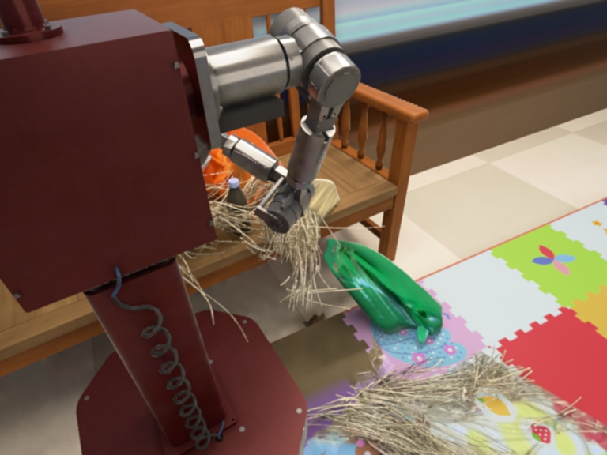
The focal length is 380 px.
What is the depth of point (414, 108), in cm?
132.6
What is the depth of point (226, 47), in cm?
51.2
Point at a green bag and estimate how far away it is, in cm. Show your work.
Location: (390, 301)
Endpoints: (328, 238), (429, 334)
Span in the image = √((429 - 328)² + (334 - 238)²) = 139 px
Real span ≈ 52.6 cm
Depth = focal length · real span / span in the image = 380 · 52.6 / 139 = 143.8 cm
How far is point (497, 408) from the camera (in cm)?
121.9
